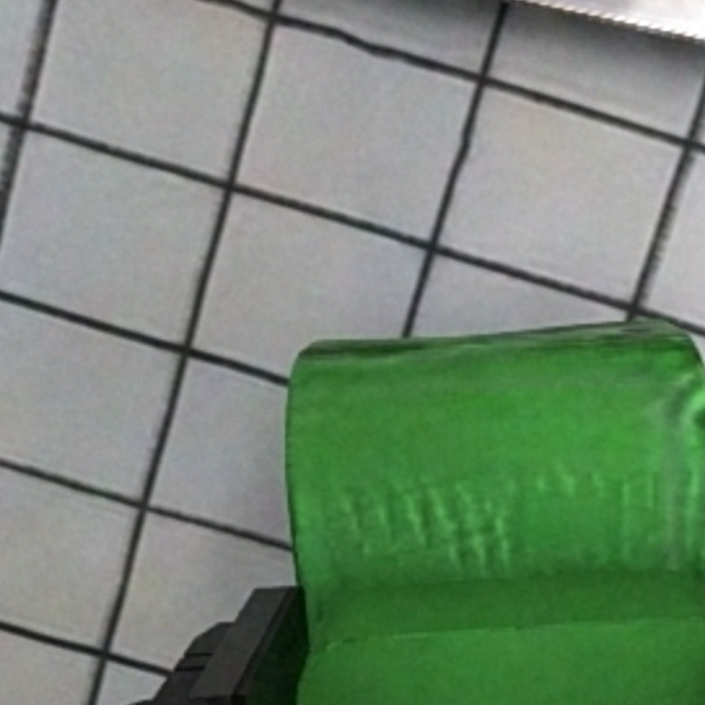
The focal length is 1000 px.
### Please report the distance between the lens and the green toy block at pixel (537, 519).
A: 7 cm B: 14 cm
B: 14 cm

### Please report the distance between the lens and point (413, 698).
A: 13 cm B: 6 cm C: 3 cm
A: 13 cm

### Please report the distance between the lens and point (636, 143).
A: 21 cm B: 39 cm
A: 21 cm

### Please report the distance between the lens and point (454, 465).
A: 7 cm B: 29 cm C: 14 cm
C: 14 cm

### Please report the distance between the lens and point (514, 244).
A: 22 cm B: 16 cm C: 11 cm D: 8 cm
A: 22 cm

